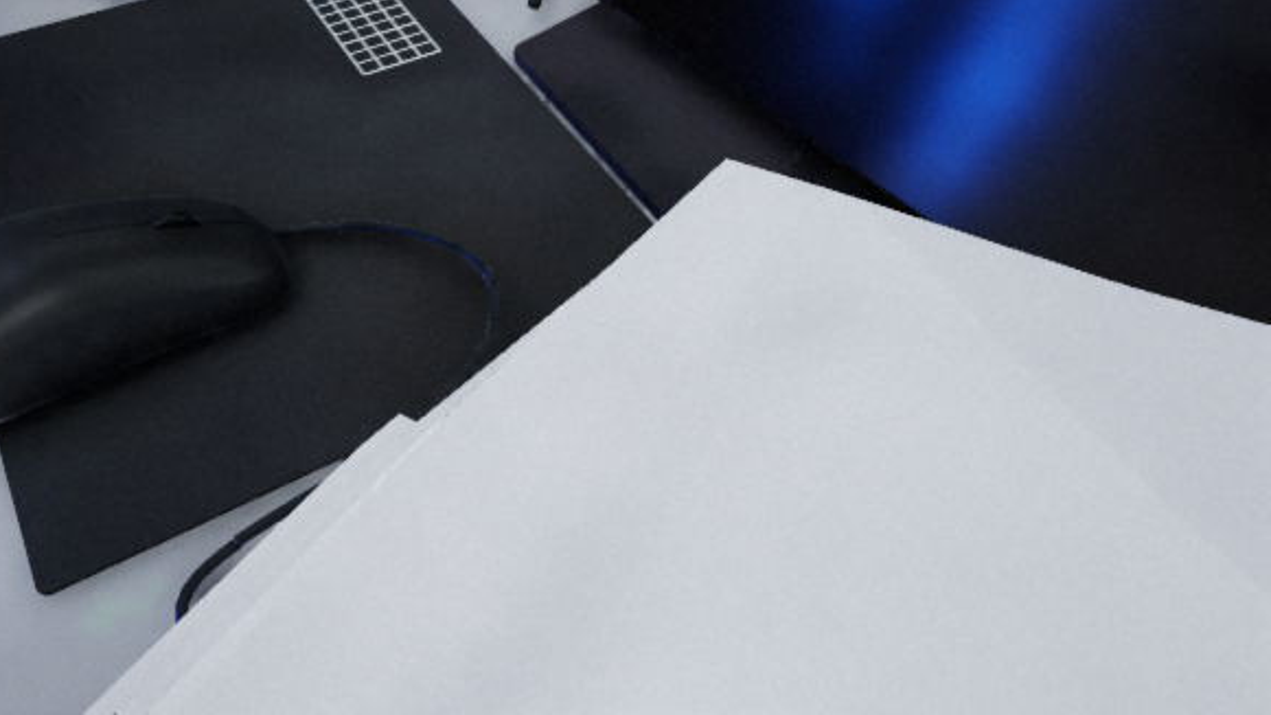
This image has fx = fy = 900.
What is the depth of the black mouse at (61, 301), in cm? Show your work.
Actual size ≈ 5.1 cm
Edges: (24, 212), (94, 379)
Size in pixels = sqrt((94 - 24)^2 + (379 - 212)^2) = 181 px
Distance from the camera = focal length * actual size / size in pixels = 900 * 5.1 / 181 = 25.4 cm
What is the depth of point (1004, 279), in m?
0.173
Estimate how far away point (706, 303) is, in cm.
17.0
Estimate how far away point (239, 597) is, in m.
0.141
